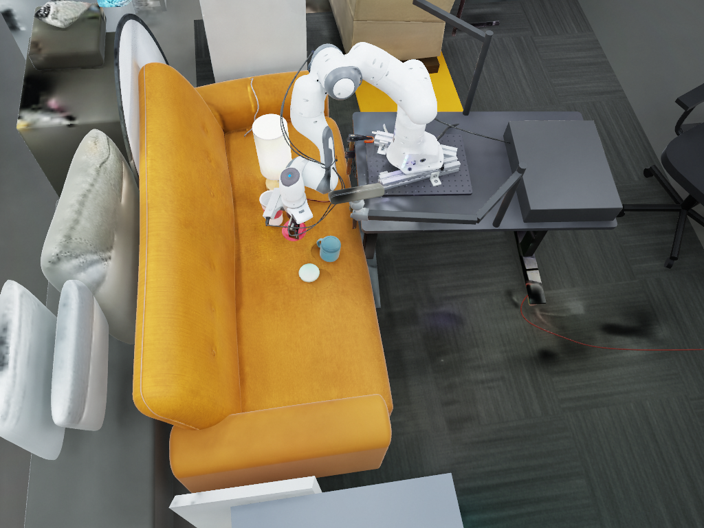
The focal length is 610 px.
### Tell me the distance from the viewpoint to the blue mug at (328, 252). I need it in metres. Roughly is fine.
2.5

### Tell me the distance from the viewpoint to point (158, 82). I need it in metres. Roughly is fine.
2.5

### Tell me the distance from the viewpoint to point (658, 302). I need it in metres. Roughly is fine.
3.1

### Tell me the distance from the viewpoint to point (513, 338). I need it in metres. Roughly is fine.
2.9

